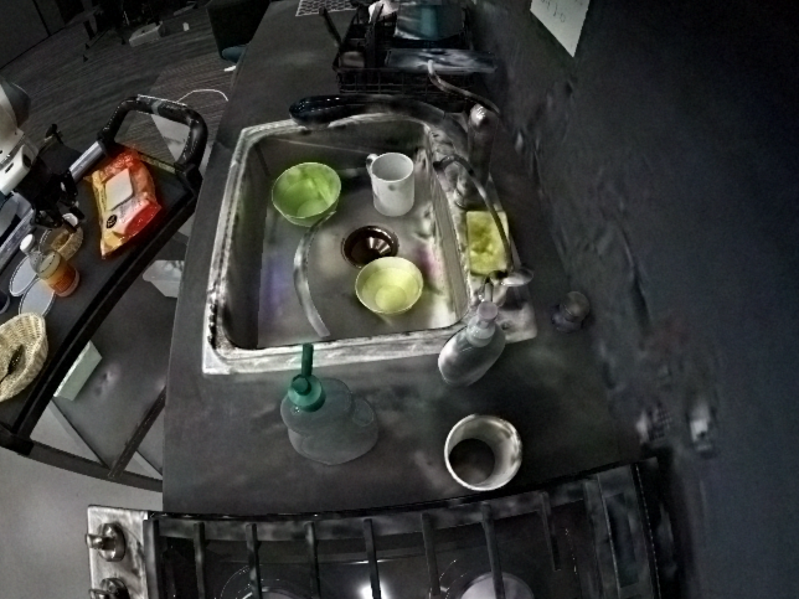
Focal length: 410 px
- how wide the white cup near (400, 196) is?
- approximately 7.9 cm
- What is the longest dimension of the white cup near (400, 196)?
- approximately 12.8 cm
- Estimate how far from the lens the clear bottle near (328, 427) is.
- approximately 32.9 cm
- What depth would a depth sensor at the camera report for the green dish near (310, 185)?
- approximately 80.4 cm
